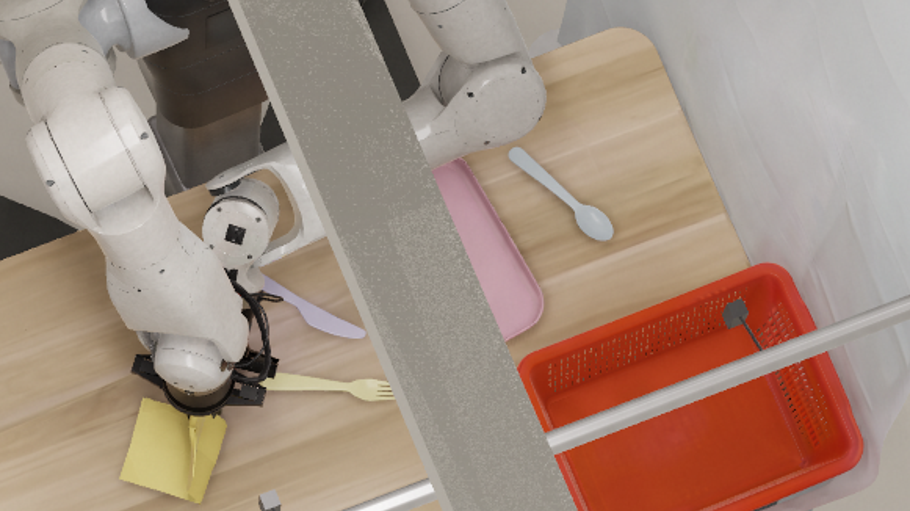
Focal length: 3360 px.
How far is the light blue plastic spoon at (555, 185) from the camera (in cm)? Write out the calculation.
Physical span ≈ 15.5 cm
Endpoints: (516, 147), (609, 238)
Apparent span = √((609 − 516)² + (238 − 147)²) = 130 px
Depth = focal length × physical span / apparent span = 3360 × 15.5 / 130 = 400.6 cm
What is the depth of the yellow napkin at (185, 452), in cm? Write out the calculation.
Physical span ≈ 9.9 cm
Endpoints: (133, 437), (216, 462)
Apparent span = √((216 − 133)² + (462 − 437)²) = 87 px
Depth = focal length × physical span / apparent span = 3360 × 9.9 / 87 = 382.3 cm
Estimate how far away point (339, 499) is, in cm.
383.0
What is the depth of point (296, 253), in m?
3.903
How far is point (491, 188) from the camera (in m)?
3.934
